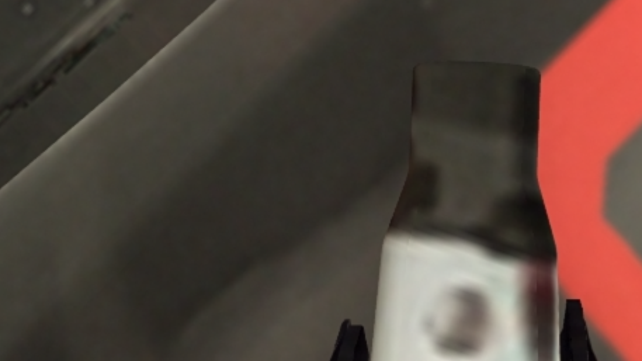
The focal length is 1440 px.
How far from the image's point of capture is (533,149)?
120 mm

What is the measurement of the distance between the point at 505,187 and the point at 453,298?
0.010 meters

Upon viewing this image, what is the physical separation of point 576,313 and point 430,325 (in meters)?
0.013

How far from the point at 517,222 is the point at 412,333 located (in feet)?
0.041

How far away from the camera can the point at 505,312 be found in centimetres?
11.5

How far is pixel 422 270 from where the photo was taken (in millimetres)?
117

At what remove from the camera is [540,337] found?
4.61 inches

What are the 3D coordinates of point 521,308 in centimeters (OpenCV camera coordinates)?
(1.6, 1.0, 11.6)

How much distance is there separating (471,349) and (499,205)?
0.039ft

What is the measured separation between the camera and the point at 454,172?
0.386 feet

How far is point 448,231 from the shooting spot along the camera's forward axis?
0.381 ft

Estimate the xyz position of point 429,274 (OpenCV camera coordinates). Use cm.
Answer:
(0.9, 0.8, 11.6)

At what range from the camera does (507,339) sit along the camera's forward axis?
0.115 metres

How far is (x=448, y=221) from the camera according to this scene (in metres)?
0.116

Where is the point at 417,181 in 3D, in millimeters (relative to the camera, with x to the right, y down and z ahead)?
(8, 0, 120)

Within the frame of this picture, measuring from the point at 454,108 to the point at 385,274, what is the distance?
0.015 m

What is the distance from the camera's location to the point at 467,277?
11.5 centimetres
